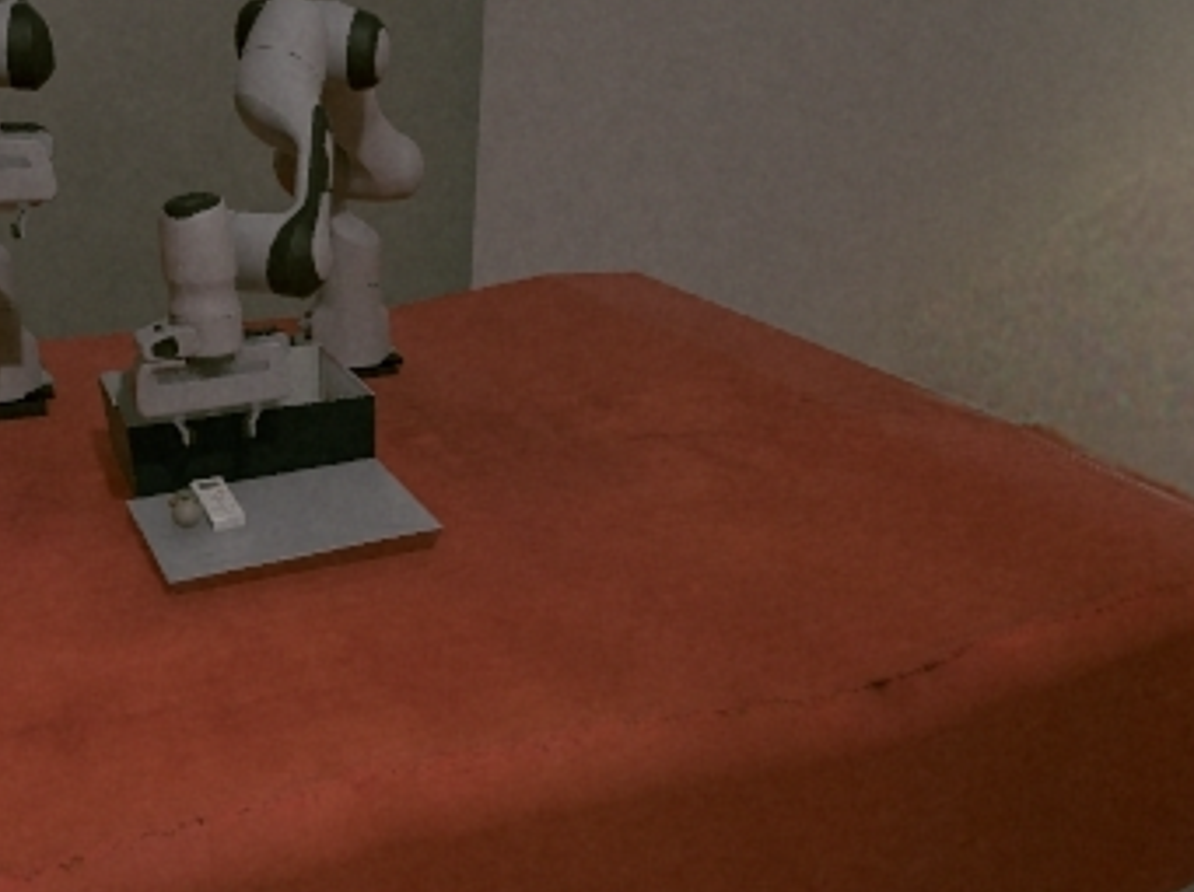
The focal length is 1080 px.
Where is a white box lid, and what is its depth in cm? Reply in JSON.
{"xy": [278, 536], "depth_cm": 135.6}
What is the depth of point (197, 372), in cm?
134.5
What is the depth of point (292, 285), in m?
1.325
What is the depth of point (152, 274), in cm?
304.7
